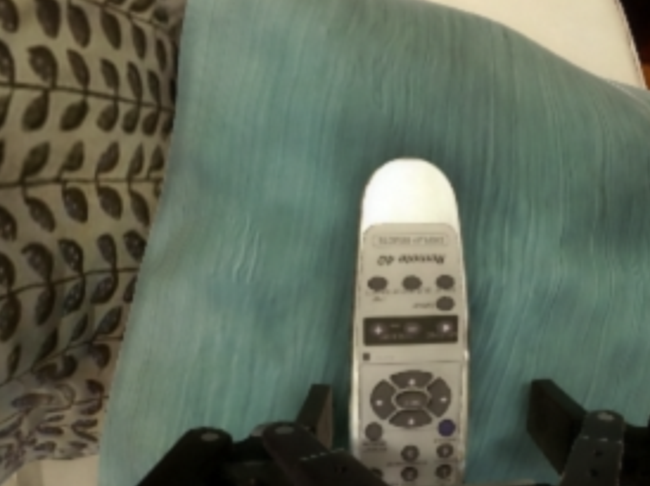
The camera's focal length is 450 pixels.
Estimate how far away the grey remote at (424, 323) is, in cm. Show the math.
True span ≈ 4.3 cm
Opposite edges: (351, 323), (469, 323)
Span in pixels = 469 − 351 = 118 px
Depth = focal length × true span / span in pixels = 450 × 4.3 / 118 = 16.4 cm
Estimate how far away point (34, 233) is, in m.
0.149
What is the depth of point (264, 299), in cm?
17.0
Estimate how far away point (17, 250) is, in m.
0.141
